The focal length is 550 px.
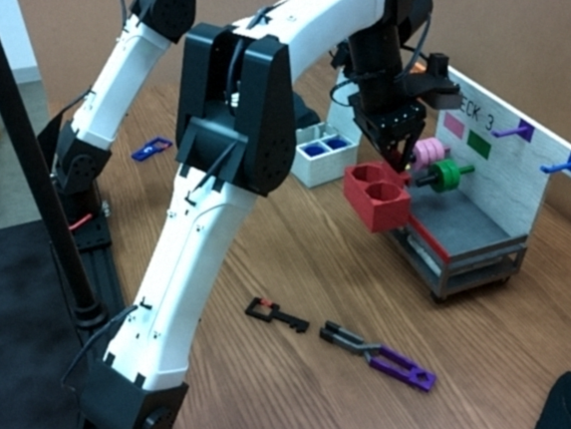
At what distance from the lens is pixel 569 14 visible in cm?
84.9

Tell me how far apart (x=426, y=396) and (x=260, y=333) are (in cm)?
23.1

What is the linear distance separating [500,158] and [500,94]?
31.0 cm

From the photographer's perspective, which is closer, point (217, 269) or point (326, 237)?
point (217, 269)

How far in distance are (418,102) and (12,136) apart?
0.459 metres

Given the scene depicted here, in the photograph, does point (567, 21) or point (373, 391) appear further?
point (567, 21)

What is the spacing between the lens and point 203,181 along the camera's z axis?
1.515ft

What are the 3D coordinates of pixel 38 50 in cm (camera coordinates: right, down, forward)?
(-55.7, -36.8, 125.5)

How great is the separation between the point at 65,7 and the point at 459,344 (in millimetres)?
1082

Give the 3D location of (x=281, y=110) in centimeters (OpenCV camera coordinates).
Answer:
(-0.3, -8.6, 45.7)

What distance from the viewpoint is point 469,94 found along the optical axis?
2.628 feet

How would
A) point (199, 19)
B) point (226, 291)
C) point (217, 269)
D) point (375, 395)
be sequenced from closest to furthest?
point (217, 269)
point (375, 395)
point (226, 291)
point (199, 19)

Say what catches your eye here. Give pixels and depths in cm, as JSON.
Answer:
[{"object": "black key", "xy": [249, 311], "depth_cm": 76.6}, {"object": "green double disc", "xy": [441, 168], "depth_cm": 79.5}, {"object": "caddy", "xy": [384, 205], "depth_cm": 72.7}]

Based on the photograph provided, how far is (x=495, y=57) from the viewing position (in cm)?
101.5

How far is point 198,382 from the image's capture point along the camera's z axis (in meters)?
0.680

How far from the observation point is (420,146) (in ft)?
2.769

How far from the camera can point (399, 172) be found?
0.747 metres

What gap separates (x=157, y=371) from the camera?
47.2cm
